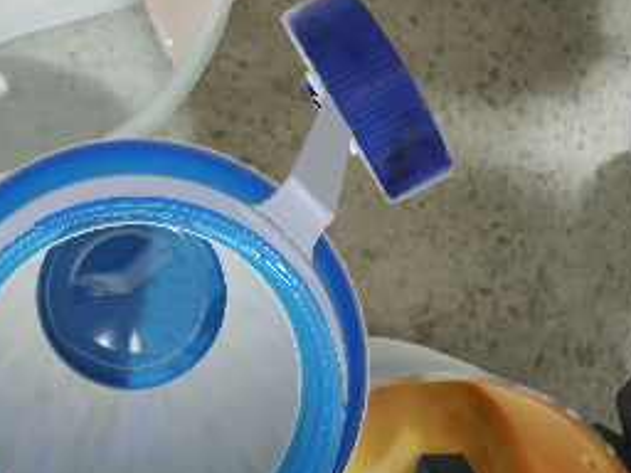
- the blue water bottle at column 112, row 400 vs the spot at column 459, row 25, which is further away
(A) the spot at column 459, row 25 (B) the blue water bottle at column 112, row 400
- (A)
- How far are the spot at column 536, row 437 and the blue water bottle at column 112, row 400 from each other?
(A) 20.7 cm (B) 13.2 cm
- (A)
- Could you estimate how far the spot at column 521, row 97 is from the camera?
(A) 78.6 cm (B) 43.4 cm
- (B)
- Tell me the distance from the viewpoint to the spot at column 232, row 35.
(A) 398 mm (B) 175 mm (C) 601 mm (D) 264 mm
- (A)
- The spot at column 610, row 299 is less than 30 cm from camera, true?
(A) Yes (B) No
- (B)
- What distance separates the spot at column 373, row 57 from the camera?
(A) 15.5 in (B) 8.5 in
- (B)
